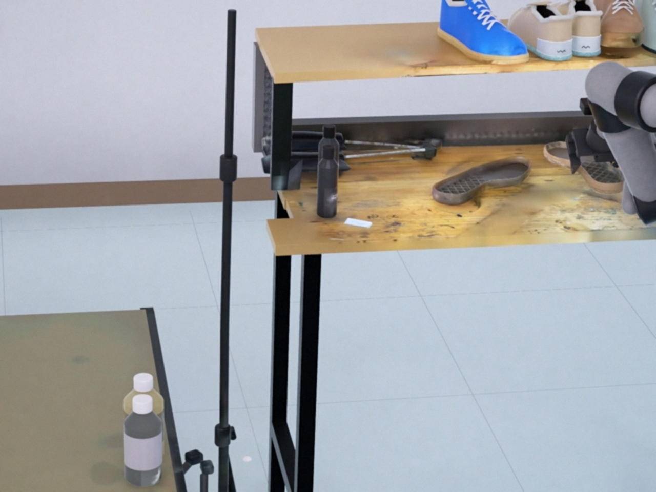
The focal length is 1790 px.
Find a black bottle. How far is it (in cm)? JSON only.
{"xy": [323, 187], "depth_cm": 349.9}
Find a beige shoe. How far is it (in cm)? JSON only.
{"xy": [532, 28], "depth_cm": 367.5}
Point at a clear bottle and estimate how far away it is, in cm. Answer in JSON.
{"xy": [140, 420], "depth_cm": 328.3}
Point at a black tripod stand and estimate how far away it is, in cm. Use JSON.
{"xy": [228, 172], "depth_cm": 318.6}
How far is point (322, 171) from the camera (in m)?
3.49
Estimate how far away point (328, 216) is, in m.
3.52
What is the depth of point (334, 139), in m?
3.55
